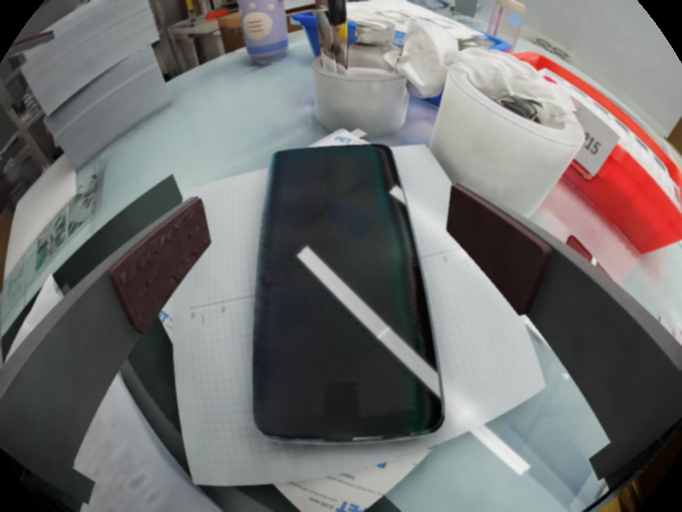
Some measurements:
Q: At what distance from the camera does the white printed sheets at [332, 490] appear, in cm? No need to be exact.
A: The camera is separated from the white printed sheets at [332, 490] by 9 cm.
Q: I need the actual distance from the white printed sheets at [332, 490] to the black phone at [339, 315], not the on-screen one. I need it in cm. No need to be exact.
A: The 3D distance between the white printed sheets at [332, 490] and the black phone at [339, 315] comes to 8 cm.
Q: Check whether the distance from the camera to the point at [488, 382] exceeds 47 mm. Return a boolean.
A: true
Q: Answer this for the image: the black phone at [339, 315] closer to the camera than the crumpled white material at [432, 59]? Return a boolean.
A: true
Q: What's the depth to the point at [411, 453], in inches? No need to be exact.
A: The point at [411, 453] appears at a camera distance of 4 in.
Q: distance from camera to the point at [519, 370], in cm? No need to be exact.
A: From the viewpoint of this photo, the point at [519, 370] is 11 cm away.
